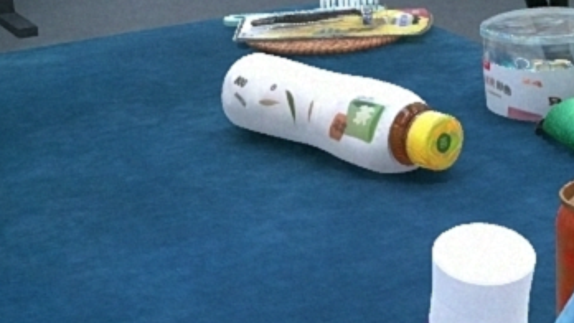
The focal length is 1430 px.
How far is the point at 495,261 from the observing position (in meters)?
0.45

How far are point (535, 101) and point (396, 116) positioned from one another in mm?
171

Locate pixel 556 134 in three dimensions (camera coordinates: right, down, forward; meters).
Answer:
(0.202, -0.020, 1.065)

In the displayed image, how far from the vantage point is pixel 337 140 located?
1039 mm

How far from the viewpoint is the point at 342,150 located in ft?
3.41

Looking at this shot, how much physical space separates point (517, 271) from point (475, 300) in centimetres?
1.6

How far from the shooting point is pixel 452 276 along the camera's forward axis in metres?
0.44

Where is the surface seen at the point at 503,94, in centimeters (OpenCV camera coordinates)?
(17.4, -5.3, 113.9)

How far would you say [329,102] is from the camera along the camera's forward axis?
41.16 inches

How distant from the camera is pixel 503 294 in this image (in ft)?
1.44

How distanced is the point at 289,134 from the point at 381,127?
0.11 m

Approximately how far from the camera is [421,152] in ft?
3.24

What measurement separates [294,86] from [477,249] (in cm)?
63.7

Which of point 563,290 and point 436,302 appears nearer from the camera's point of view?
point 436,302

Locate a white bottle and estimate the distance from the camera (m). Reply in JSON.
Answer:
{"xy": [314, 114], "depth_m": 1.056}

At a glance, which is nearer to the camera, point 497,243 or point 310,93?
point 497,243

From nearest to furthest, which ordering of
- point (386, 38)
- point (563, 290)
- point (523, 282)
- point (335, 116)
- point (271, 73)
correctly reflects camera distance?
point (523, 282)
point (563, 290)
point (335, 116)
point (271, 73)
point (386, 38)

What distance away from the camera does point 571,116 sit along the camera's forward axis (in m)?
1.06
